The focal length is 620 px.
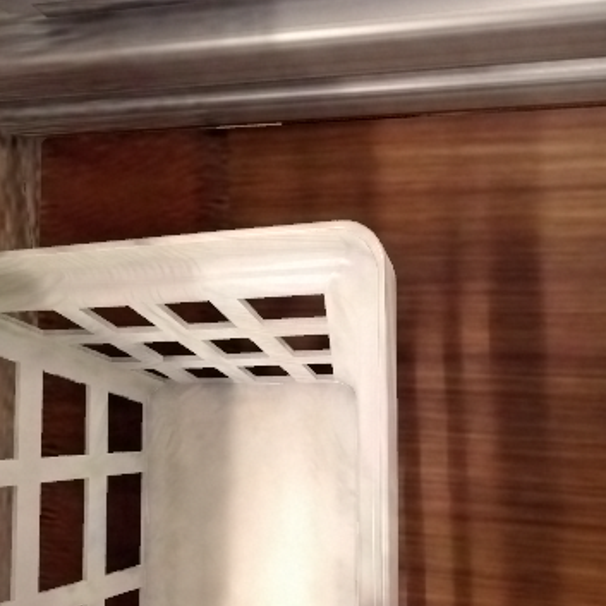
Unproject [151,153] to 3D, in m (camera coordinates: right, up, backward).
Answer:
(-0.041, 0.040, -0.181)

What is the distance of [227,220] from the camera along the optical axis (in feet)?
0.567

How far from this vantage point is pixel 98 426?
157 millimetres

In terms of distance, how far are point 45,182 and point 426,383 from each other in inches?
4.90

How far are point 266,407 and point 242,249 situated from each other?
6.5 centimetres

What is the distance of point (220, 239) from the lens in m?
0.102

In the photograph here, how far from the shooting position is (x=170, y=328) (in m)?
0.130

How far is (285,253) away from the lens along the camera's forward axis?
0.350 feet

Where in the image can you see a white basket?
(261, 502)

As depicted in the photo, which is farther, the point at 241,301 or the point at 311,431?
the point at 311,431

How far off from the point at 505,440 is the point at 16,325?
0.377 feet

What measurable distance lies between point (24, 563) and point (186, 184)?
104 millimetres

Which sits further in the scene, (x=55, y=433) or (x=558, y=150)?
(x=55, y=433)

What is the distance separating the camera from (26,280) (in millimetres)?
124

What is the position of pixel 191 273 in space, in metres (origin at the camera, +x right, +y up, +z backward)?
(-0.020, 0.005, -0.114)

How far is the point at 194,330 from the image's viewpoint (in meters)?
0.130

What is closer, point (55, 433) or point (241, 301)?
point (241, 301)

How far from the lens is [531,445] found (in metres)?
0.144
